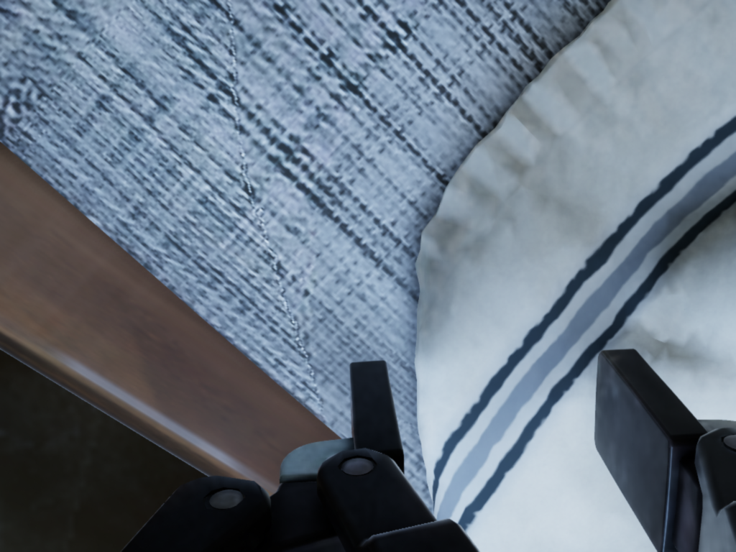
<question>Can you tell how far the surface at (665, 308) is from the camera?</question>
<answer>Somewhere near 0.18 m.</answer>
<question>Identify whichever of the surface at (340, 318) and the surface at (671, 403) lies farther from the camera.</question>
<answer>I think the surface at (340, 318).</answer>
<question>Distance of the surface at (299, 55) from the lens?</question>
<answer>It's 0.17 m away.</answer>
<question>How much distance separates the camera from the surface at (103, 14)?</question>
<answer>The surface at (103, 14) sits about 0.16 m away.</answer>
